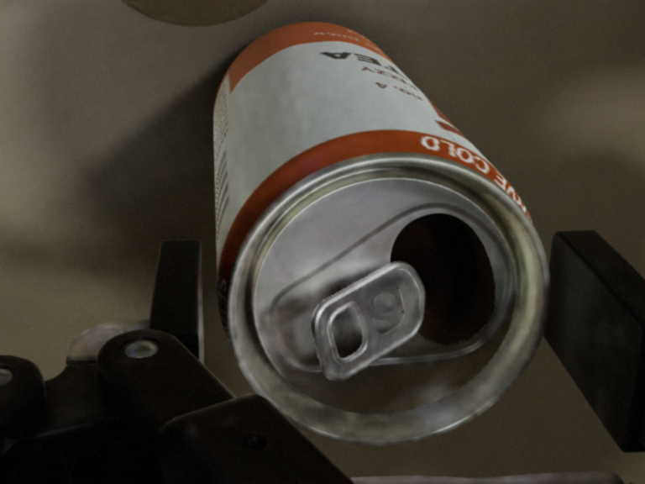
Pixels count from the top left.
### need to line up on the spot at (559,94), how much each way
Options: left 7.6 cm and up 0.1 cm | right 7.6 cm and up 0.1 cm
right 7.6 cm and up 0.1 cm

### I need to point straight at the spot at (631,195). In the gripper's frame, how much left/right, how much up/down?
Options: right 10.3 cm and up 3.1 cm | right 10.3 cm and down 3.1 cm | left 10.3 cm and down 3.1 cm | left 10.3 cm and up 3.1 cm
right 10.3 cm and down 3.1 cm

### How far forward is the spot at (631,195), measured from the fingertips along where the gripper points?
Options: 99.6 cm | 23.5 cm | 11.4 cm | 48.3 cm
11.4 cm

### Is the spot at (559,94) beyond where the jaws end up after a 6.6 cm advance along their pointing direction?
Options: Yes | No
Yes

